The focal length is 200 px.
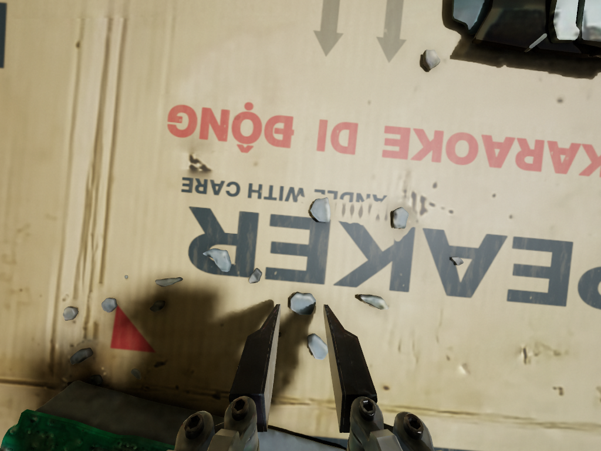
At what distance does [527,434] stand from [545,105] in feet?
0.778

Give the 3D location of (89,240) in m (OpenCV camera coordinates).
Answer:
(-0.151, 0.011, 0.144)

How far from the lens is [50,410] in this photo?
0.121m

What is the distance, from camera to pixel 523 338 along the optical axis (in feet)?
0.478

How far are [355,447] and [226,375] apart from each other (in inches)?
4.44

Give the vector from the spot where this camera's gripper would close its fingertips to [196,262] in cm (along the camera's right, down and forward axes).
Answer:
(-7.6, -2.7, 1.2)

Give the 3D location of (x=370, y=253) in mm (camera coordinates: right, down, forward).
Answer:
(50, 20, 145)

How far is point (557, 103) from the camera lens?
0.144 meters

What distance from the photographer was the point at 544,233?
0.475 ft

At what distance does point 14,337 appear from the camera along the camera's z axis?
0.145 m

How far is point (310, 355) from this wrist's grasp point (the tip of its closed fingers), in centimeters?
4.3

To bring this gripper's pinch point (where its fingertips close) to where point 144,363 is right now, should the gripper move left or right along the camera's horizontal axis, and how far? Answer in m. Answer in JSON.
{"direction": "left", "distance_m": 0.113}

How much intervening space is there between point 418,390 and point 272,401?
10.5 centimetres

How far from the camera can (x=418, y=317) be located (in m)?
0.145

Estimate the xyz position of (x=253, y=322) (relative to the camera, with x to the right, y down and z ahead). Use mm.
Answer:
(-34, 69, 145)

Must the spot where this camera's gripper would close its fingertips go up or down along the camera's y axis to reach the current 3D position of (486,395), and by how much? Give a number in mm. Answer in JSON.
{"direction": "down", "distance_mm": 69}

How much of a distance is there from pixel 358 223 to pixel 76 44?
23.6cm

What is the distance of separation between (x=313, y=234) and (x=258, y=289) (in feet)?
0.182

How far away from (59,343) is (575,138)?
39.7 cm

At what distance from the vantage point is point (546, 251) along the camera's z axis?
145 mm

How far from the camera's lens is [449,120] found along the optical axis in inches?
5.65

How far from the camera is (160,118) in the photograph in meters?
0.143
